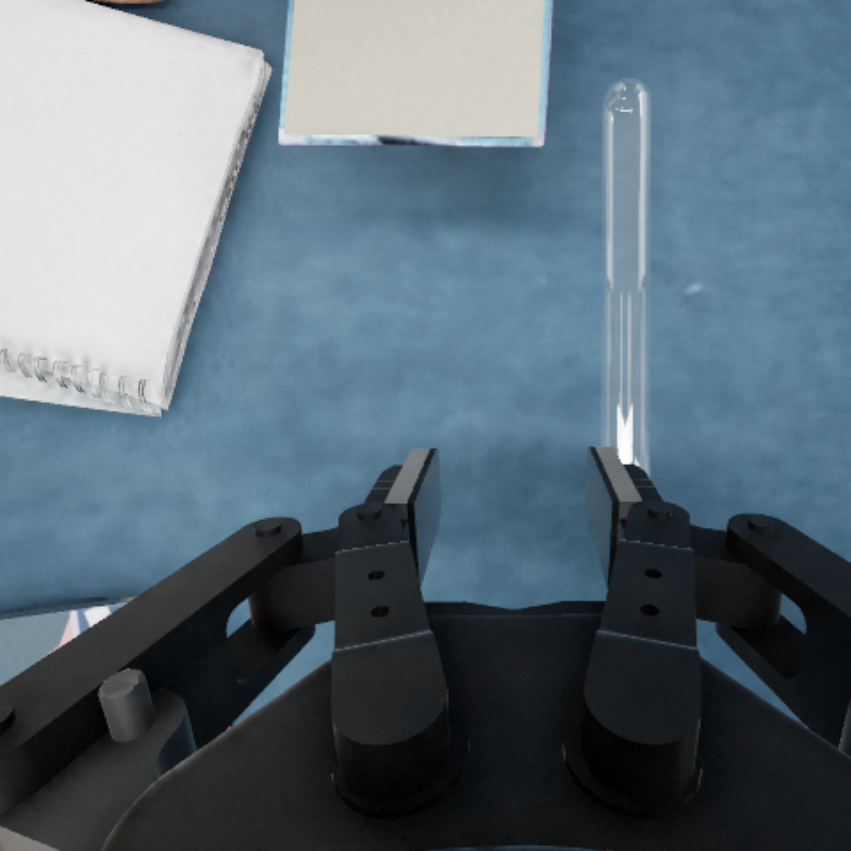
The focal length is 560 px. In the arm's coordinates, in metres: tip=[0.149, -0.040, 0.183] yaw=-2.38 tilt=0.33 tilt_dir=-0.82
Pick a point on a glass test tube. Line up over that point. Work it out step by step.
Glass test tube: at (635, 343)
Where the gripper would land: (512, 465)
Offset right in the image: about 0.048 m
Offset up in the image: about 0.048 m
Image right, in the arm's axes = (cos(yaw), sin(yaw)) = (cos(-2.38), sin(-2.38)) = (-0.724, -0.690)
Image up, in the arm's axes = (-sin(yaw), cos(yaw)) = (0.690, -0.724)
Move = offset right * image right + offset up * image up = 0.048 * (-0.724, -0.690) + 0.048 * (0.690, -0.724) = (-0.002, -0.068) m
Goal = tip + move = (0.149, -0.040) + (-0.002, -0.068) = (0.147, -0.108) m
Length of the move = sqrt((-0.002)^2 + (-0.068)^2) = 0.068 m
Lined up already (within 0.02 m)? 0.068 >= 0.02, so no
